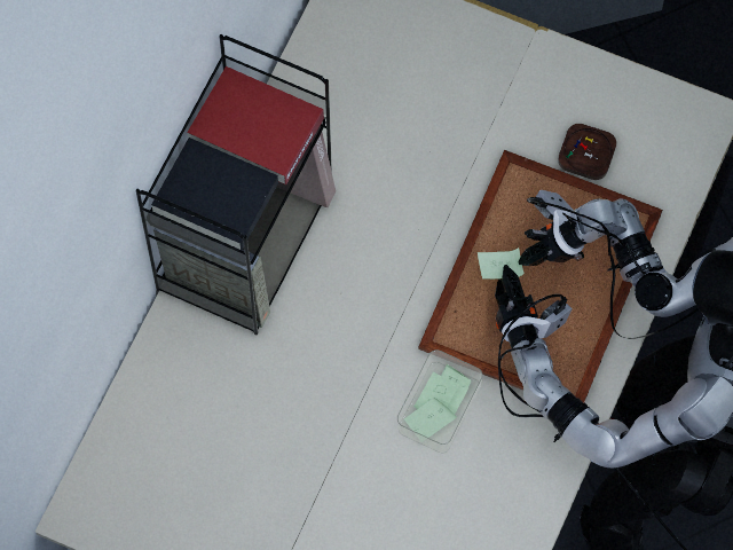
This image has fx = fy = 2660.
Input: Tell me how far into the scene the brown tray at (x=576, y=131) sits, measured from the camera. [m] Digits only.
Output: 4.71
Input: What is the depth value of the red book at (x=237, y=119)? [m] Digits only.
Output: 4.36
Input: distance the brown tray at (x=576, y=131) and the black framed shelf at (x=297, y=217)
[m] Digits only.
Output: 0.52
